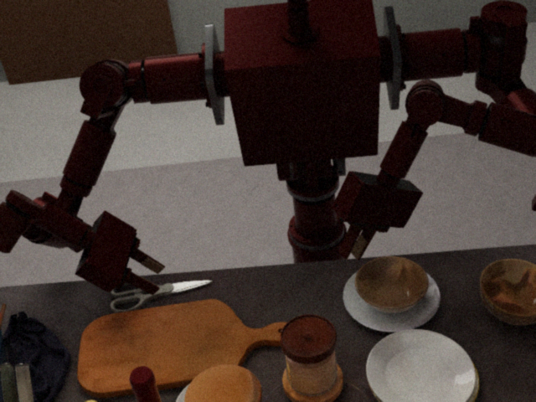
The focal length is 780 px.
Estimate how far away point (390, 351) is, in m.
1.335
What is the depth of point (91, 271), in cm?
141.0
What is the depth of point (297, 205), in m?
1.839
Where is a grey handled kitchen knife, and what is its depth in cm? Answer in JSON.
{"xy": [24, 390], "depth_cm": 106.8}
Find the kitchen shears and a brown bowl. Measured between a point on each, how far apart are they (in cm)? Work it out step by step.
Kitchen shears: at (124, 295), depth ≈ 153.1 cm
Brown bowl: at (389, 276), depth ≈ 147.3 cm
Difference across the image ≈ 50.9 cm
Depth difference = 153.1 - 147.3 = 5.8 cm
Distance = √(difference across the image² + depth difference²) = √(50.9² + 5.8²) = 51.2 cm
